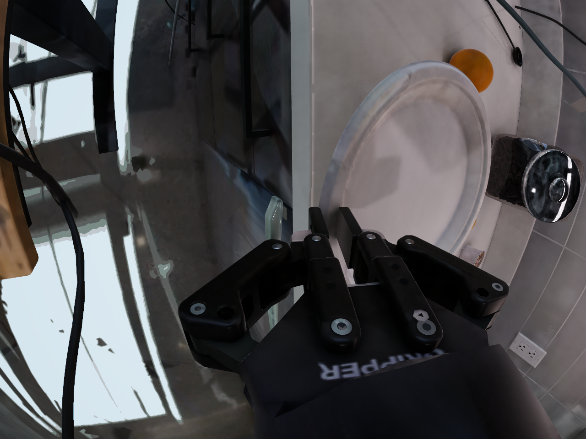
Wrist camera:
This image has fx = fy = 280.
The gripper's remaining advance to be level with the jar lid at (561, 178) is 11.5 cm.
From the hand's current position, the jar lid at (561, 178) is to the right.
